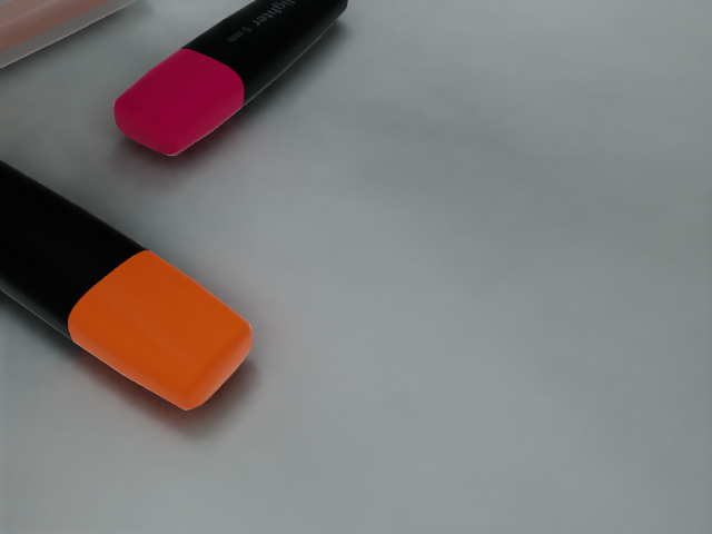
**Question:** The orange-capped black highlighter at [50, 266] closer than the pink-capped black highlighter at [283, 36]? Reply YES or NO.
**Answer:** YES

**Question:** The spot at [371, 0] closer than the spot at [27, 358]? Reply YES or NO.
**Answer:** NO

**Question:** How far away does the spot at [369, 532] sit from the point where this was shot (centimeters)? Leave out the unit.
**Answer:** 13.5

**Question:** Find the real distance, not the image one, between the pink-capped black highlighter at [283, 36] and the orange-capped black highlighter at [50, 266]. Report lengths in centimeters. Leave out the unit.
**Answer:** 11.1

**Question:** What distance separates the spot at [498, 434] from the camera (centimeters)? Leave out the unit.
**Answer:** 15.3

